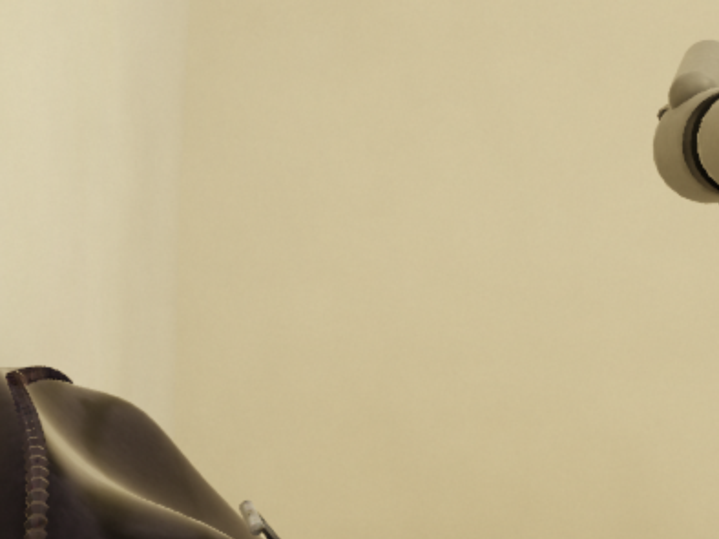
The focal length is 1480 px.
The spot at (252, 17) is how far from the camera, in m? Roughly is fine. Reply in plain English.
The depth is 2.1 m.
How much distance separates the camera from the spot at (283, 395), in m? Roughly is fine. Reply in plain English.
I'd say 2.1 m.
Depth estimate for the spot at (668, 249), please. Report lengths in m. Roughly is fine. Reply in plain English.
The depth is 2.2 m.
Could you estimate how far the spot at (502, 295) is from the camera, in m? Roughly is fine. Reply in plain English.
I'd estimate 2.1 m.
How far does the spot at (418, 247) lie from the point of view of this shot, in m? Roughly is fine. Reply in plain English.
2.1 m from the camera.
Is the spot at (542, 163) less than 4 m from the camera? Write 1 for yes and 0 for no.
1
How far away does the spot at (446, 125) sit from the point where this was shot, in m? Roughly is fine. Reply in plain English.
2.1 m.
